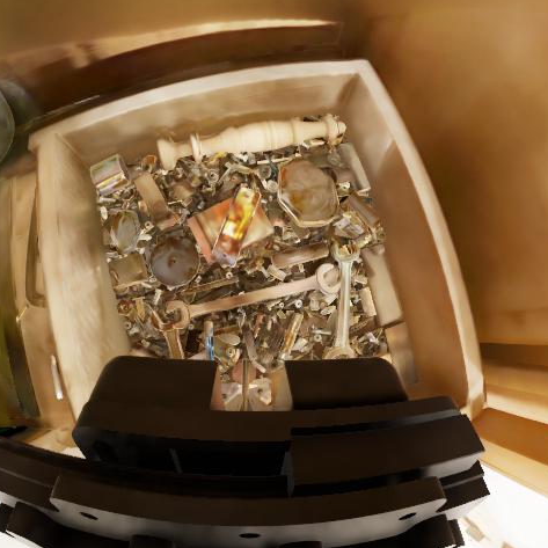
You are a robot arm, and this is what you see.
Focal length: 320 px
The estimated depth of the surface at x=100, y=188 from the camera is 24.5 centimeters.
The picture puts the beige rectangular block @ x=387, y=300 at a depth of 29.3 centimeters.
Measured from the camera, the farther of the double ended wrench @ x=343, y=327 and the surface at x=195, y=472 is the double ended wrench @ x=343, y=327.
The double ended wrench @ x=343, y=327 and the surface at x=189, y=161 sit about 20.6 centimeters from each other.
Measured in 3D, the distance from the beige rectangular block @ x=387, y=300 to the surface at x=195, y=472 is 27.7 centimeters.
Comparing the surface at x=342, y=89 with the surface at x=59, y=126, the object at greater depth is the surface at x=342, y=89.
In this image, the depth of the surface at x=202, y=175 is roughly 29.0 centimeters.
